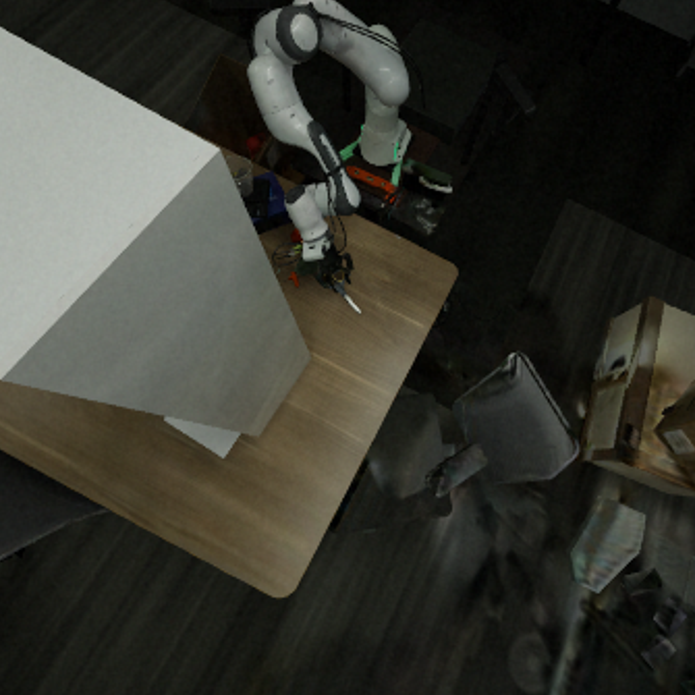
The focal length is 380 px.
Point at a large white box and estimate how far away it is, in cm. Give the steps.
Location: (146, 235)
Edges: (6, 381), (155, 112)
Span in the image = sqrt((155 - 6)^2 + (381 - 112)^2) = 308 px
Physical span: about 30.4 cm
Depth = focal length * physical span / span in the image = 380 * 30.4 / 308 = 37.5 cm
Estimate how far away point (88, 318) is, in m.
0.372
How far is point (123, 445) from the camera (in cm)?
113.9
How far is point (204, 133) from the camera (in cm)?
187.2
